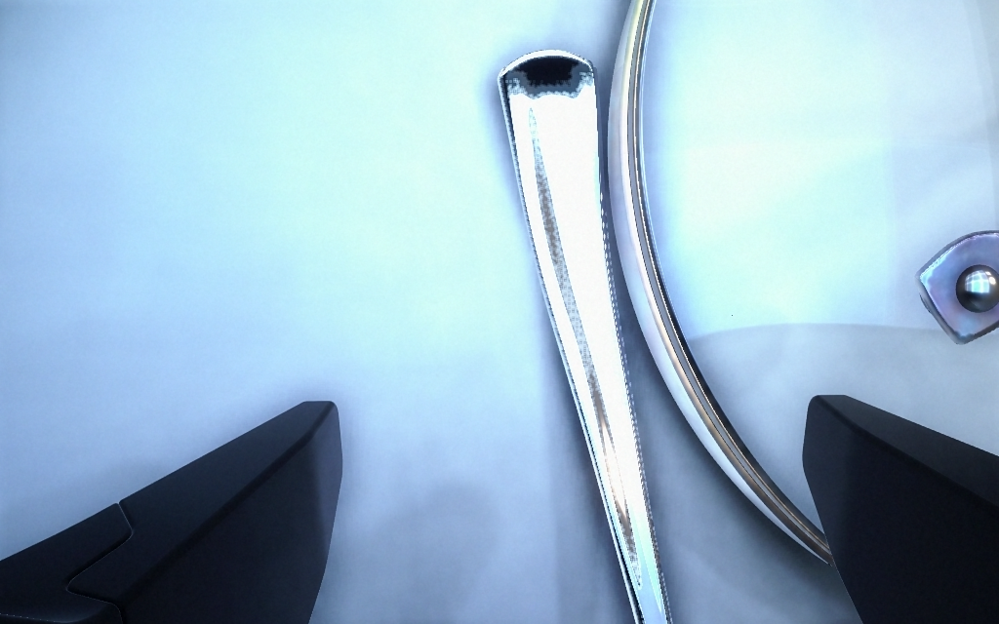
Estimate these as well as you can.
Question: left shift needed to align gripper with pixel 647,278? (Y/N)
Answer: N

Question: For a straight-on approach to the silver spoon seen at 532,96, what lateral and vertical repositioning does the gripper need first? Report lengths in cm. A rough figure will do.
Answer: In the wrist camera view, aligning the jaws with the silver spoon seen at 532,96 takes a move of 0 centimeters left and 4 centimeters up.

Question: Need the left-right offset of pixel 430,33 wrt the fingertips. Report lengths in cm. A rough figure will do.
Answer: Seen from the wrist camera, pixel 430,33 is offset from the fingertips by 2 centimeters left.

Question: Report the depth value at the silver spoon seen at 532,96. Report lengths in cm. A rough figure will do.
Answer: The z-distance from the camera to the silver spoon seen at 532,96 is 14 centimeters.

